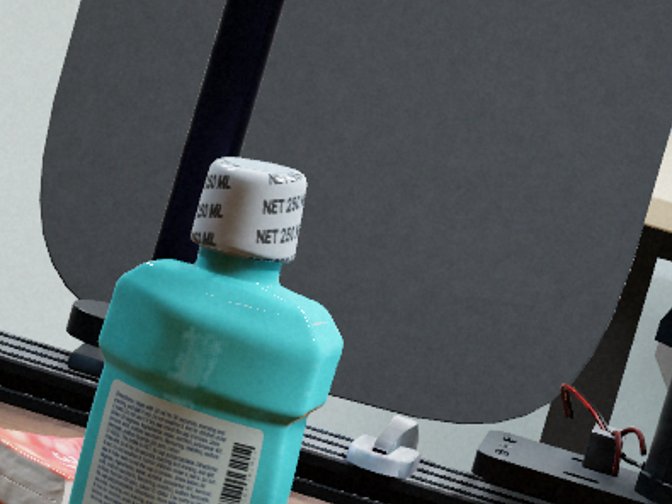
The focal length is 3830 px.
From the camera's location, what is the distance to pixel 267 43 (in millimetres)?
1639

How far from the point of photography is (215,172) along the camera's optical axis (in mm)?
1213

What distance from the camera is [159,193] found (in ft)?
9.544

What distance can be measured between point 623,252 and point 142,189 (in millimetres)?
369

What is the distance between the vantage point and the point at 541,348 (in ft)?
9.553

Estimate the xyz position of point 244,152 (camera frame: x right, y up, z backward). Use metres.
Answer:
(-0.070, 0.076, -2.911)

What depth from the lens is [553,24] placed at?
9.568ft

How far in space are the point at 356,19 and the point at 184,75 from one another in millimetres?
137

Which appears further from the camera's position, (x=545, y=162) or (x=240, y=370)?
(x=545, y=162)

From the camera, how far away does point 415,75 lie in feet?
9.560

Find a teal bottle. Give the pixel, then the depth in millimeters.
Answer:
[205, 452], 1212 millimeters

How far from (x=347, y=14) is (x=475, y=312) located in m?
0.246

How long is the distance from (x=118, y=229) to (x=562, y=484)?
4.390 feet

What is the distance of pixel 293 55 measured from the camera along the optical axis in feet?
9.556

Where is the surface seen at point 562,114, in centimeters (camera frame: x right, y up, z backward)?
(17.2, 10.4, -291.5)

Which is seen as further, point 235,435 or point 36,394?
point 36,394

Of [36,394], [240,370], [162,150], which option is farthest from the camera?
[162,150]

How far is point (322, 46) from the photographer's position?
9.557 feet
